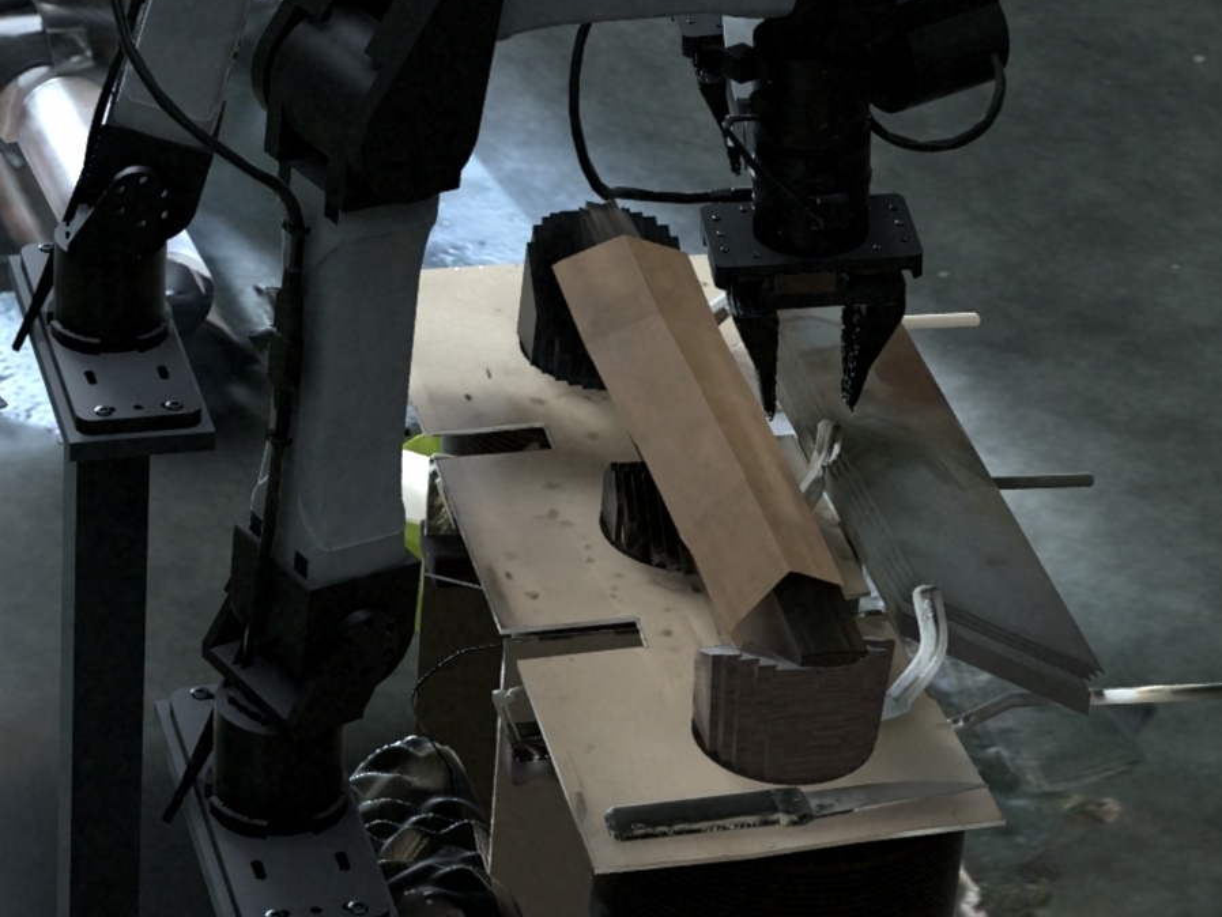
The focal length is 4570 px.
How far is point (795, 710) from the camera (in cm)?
225.2
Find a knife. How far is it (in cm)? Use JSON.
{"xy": [735, 810], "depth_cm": 222.7}
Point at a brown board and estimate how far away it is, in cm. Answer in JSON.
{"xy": [633, 283], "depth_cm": 251.9}
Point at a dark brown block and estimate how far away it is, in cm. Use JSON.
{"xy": [787, 728], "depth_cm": 225.6}
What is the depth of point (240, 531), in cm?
213.0
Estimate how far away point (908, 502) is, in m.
2.428
